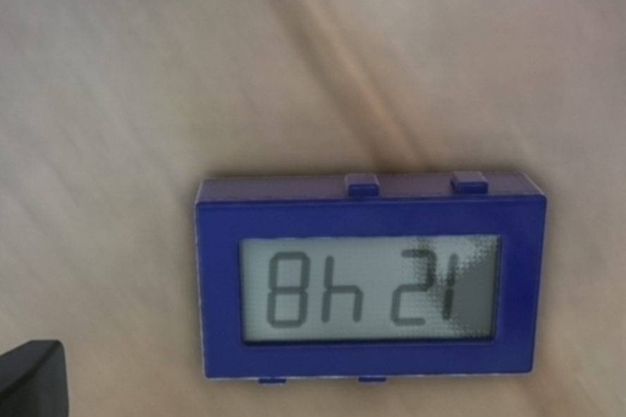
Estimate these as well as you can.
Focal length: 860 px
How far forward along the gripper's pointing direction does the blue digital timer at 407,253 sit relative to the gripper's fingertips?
approximately 0.041 metres
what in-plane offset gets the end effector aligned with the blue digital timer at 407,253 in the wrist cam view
right by 0.008 metres, then up by 0.002 metres
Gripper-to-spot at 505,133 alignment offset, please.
right by 0.026 metres, then up by 0.020 metres
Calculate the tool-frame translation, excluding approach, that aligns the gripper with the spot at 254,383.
left by 0.019 metres, then down by 0.031 metres
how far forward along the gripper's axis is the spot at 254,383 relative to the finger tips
approximately 0.056 metres
